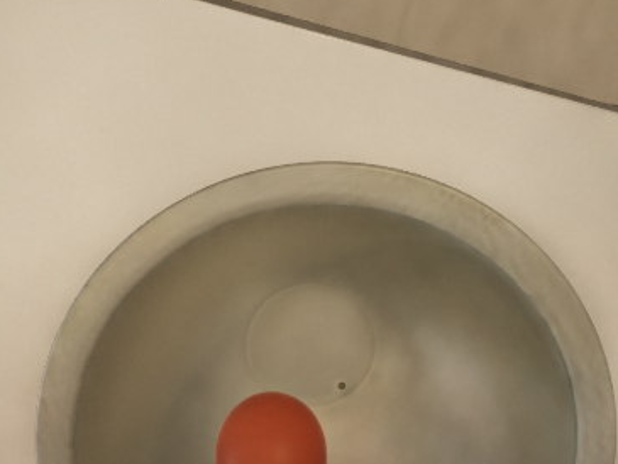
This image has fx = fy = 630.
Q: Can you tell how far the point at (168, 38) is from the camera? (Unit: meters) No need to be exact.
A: ~0.16 m
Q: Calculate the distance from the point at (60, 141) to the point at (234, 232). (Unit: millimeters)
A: ~65 mm
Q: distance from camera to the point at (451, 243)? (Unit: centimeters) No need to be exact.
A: ~20 cm
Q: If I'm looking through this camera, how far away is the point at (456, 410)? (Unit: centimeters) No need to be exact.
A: ~24 cm
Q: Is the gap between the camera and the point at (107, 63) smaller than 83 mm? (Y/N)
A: N
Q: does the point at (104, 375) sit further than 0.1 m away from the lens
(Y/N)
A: Y
